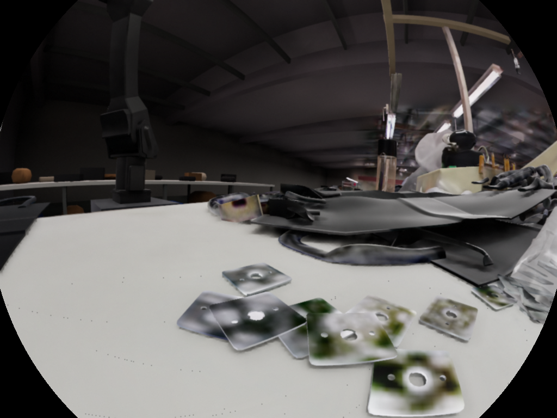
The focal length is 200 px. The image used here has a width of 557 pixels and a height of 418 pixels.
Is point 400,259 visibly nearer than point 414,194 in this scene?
Yes

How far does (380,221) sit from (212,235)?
13.6cm

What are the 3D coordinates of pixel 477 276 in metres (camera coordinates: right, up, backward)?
(0.112, -0.038, -0.067)

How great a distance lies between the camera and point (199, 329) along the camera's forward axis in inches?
1.72

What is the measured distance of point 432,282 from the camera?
0.075 m

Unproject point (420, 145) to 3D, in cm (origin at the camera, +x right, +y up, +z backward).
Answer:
(71.7, 32.1, -79.8)

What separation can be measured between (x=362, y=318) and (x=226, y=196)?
0.244 meters

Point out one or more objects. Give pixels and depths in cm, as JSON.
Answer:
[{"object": "square plate", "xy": [255, 284], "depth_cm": 7.3}, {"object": "clear bottle", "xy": [389, 170], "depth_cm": 54.5}]

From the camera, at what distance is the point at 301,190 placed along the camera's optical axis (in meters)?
0.285

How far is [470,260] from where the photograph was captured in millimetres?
92

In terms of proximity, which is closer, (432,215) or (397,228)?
(397,228)

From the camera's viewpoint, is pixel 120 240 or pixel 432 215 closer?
pixel 120 240

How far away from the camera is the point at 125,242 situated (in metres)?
0.099

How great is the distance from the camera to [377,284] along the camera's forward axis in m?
0.078

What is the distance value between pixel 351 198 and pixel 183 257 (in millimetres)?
259

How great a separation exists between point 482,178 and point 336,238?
0.643 metres

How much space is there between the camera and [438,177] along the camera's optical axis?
1.557ft

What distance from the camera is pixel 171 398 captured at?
0.022 m
